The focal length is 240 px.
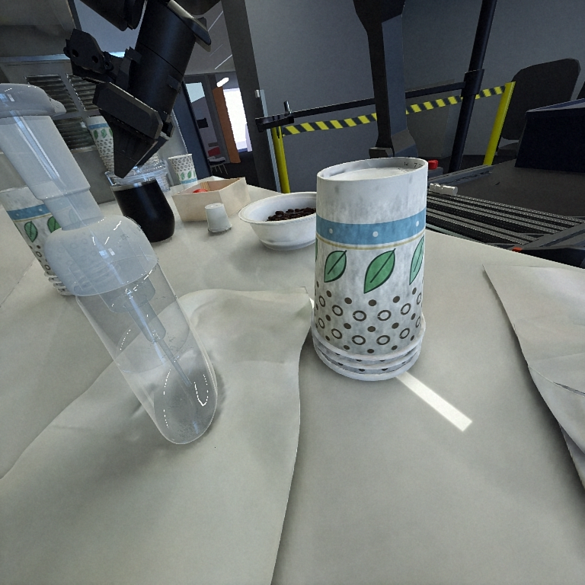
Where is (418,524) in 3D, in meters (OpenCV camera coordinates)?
(0.061, 0.112, 0.117)

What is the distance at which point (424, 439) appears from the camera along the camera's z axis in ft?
0.48

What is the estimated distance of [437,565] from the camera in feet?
0.35

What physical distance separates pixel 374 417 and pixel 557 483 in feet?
0.29

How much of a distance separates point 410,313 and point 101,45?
181.5cm

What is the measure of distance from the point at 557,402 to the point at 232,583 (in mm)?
185

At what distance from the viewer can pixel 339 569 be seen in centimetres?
10.9

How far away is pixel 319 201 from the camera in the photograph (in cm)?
14.2

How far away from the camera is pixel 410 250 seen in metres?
0.14

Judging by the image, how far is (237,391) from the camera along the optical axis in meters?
0.19

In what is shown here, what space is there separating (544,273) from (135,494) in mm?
377

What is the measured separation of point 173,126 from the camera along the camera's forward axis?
1.332 feet

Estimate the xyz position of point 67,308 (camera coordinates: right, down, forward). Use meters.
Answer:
(-0.312, 0.022, 0.338)

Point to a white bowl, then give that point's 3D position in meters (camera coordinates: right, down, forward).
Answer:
(280, 241), at (-0.018, -0.077, 0.364)

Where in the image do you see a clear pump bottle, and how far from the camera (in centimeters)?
[145,314], 12.6 centimeters

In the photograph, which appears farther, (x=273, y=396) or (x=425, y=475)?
(x=273, y=396)

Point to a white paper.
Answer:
(541,286)

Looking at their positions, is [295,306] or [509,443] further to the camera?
[295,306]

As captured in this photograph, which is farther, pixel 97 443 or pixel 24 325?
pixel 24 325

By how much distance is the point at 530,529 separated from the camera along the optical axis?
4.37 inches
